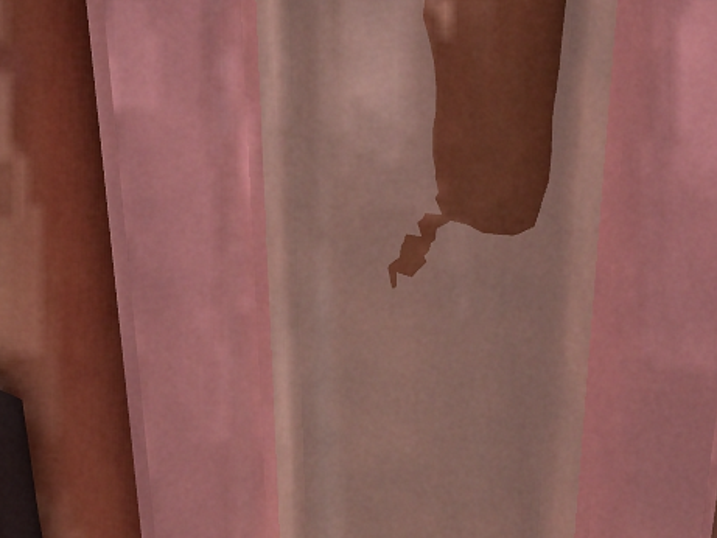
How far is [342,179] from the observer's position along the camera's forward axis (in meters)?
0.08

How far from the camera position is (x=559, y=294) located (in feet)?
0.26

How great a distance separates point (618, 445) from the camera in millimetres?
71

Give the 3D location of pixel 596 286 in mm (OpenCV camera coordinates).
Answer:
(17, 1, 69)

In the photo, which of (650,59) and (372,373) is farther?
(372,373)

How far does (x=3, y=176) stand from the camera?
7.8cm

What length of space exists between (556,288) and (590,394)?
0.01m

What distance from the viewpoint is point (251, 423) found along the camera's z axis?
71 mm

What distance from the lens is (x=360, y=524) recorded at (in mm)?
88

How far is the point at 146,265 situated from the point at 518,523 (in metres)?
0.04

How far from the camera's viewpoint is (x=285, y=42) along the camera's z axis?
0.07 meters

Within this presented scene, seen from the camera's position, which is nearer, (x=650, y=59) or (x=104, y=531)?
(x=650, y=59)

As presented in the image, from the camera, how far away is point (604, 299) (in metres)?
0.07

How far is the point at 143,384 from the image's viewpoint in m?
0.07

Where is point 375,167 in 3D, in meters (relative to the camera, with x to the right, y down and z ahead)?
(0.001, -0.008, 0.077)

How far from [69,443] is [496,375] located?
0.04m

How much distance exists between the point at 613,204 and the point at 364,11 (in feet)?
0.08

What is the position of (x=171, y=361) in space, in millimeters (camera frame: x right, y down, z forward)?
(-13, 7, 69)
